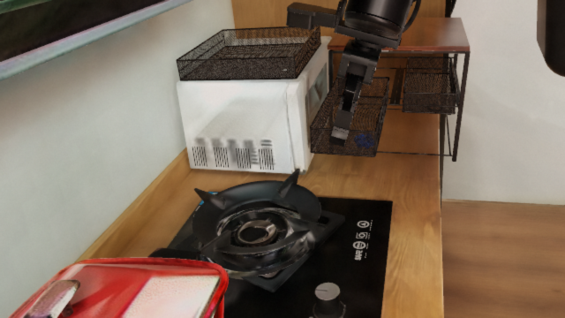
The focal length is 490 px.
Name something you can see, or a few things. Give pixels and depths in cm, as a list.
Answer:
- black metal rack (461, 94): 106.4 cm
- stove fixture (250, 193): 99.5 cm
- red pot lid (92, 281): 53.4 cm
- black mesh tray (283, 49): 126.9 cm
- black mesh drawer (427, 94): 108.8 cm

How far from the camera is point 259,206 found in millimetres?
1021

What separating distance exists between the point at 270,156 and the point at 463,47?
1.548ft

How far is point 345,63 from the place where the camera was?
2.433 ft

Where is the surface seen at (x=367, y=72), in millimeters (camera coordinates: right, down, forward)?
(128, -129, 740)

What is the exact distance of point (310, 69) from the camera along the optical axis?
111.3 cm

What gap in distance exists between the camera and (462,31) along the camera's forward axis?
1.136 meters

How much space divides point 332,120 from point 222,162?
30.8cm

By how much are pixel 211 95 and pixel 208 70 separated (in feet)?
0.184

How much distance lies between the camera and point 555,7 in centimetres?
69.0

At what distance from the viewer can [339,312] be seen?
734 millimetres

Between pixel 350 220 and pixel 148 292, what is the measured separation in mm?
512

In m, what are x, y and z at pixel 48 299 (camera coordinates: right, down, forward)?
(-0.217, 0.130, 0.456)

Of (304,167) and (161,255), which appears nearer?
(161,255)

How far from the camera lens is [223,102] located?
1.089 meters

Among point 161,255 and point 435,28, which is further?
point 435,28

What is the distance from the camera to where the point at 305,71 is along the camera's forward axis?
3.585 feet

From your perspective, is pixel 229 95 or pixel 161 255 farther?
pixel 229 95
